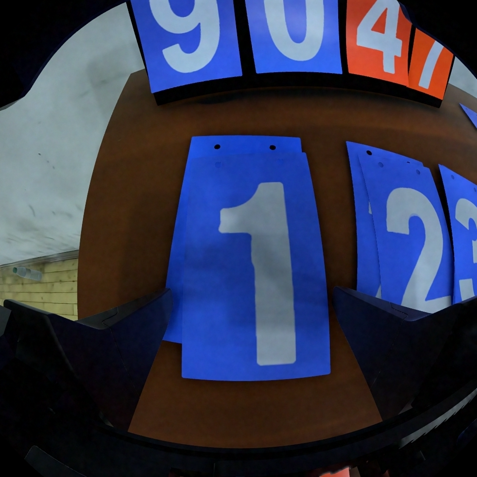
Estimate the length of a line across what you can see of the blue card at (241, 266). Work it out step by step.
True size ≈ 7.9 cm
Endpoints: (184, 269), (324, 264)
Size in the image = sqrt((324 - 184)^2 + (269 - 264)^2) = 140 px
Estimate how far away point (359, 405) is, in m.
0.087
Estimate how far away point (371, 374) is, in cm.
6.3
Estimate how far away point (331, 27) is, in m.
0.105
